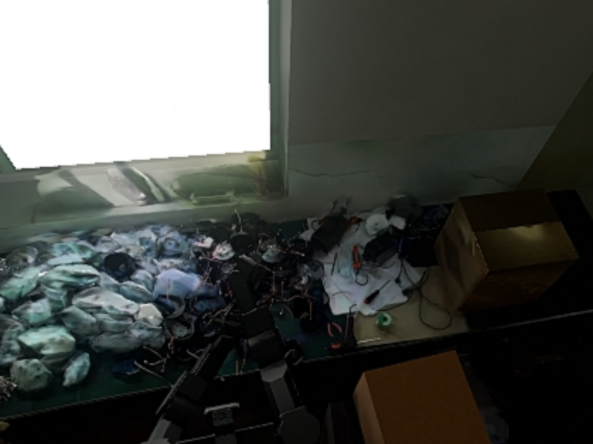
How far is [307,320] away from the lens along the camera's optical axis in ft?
6.77

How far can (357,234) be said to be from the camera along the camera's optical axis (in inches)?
92.03

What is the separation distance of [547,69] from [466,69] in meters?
0.34

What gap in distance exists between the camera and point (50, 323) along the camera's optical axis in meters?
2.01

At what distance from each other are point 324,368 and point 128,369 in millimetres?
1133

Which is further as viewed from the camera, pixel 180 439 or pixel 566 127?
pixel 566 127

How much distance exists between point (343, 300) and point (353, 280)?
0.11m

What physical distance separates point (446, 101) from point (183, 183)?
3.793ft

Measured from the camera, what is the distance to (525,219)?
6.322 ft

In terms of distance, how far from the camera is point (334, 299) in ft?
7.02

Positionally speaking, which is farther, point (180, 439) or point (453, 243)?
point (453, 243)

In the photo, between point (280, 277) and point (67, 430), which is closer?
point (280, 277)

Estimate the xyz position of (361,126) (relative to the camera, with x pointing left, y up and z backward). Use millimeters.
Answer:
(-255, 365, -1906)

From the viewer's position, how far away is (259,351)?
164.1 cm

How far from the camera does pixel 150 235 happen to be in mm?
2158

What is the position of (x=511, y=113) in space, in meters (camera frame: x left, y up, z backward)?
(-0.888, 0.446, -1.970)

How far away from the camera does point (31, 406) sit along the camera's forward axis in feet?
6.17
